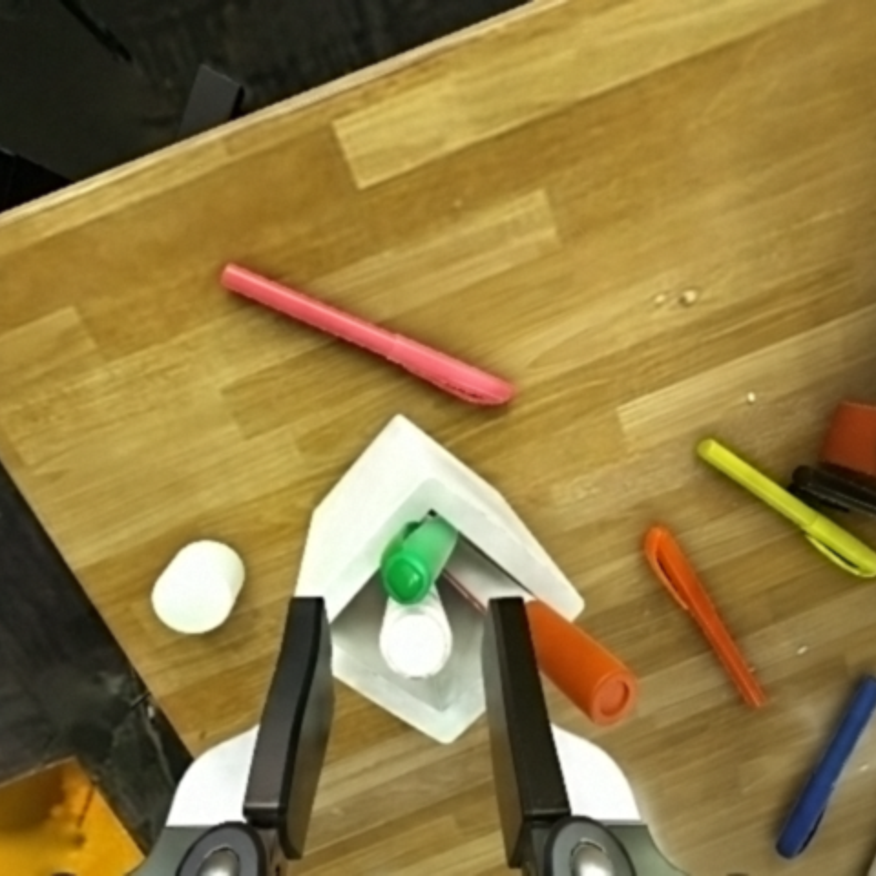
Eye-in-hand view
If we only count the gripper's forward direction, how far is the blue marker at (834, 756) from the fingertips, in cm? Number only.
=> 6.4
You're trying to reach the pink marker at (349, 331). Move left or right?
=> left
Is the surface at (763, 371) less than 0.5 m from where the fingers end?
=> yes
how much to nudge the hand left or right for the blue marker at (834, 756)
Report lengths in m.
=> right 0.267
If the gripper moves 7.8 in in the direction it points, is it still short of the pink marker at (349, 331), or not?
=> no
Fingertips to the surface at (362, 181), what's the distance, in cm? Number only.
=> 17.9
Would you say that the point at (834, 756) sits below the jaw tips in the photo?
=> yes
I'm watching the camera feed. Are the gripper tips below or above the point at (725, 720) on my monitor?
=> above
